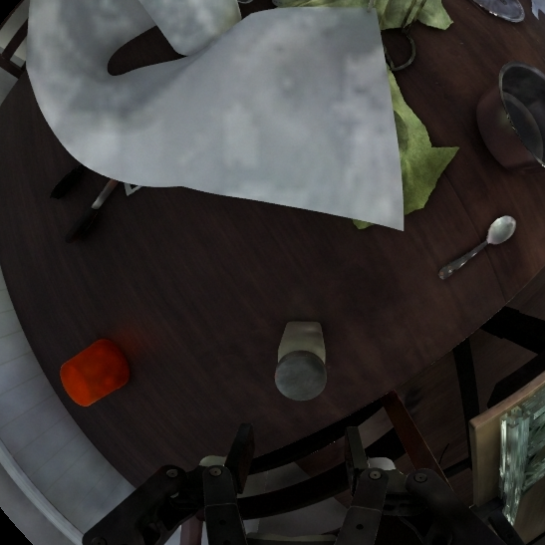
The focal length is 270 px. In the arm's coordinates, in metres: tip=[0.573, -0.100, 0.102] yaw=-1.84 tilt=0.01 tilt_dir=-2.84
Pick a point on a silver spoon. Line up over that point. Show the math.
Silver spoon: pixel (498, 236)
Going straight down, the gripper lands at: (302, 379)
Offset right in the picture ≈ 0.253 m
Offset up in the picture ≈ 0.122 m
Picture right, in the arm's axes = (cos(yaw), sin(yaw)) = (cos(-1.84), sin(-1.84)) = (-0.266, -0.964)
Picture up, in the arm's axes = (-sin(yaw), cos(yaw)) = (0.964, -0.266)
Move = offset right × picture right + offset up × picture up = 0.253 × (-0.266, -0.964) + 0.122 × (0.964, -0.266) = (0.050, -0.276) m
New position = tip + move = (0.573, -0.100) + (0.050, -0.276) = (0.623, -0.376) m
Distance to move = √(0.050² + (-0.276)²) = 0.280 m
Already lined up (within 0.02 m)? 0.280 ≥ 0.02, so no
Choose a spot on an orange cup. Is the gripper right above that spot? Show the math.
Orange cup: pixel (101, 378)
Going straight down, the gripper lands at: (302, 379)
Offset right in the picture ≈ -0.260 m
Offset up in the picture ≈ -0.055 m
Picture right, in the arm's axes = (cos(yaw), sin(yaw)) = (cos(-1.84), sin(-1.84)) = (-0.266, -0.964)
Picture up, in the arm's axes = (-sin(yaw), cos(yaw)) = (0.964, -0.266)
Move = offset right × picture right + offset up × picture up = -0.260 × (-0.266, -0.964) + (-0.055) × (0.964, -0.266) = (0.016, 0.265) m
New position = tip + move = (0.573, -0.100) + (0.016, 0.265) = (0.589, 0.165) m
Distance to move = √(0.016² + 0.265²) = 0.265 m
Lined up (within 0.02 m)? 0.265 ≥ 0.02, so no
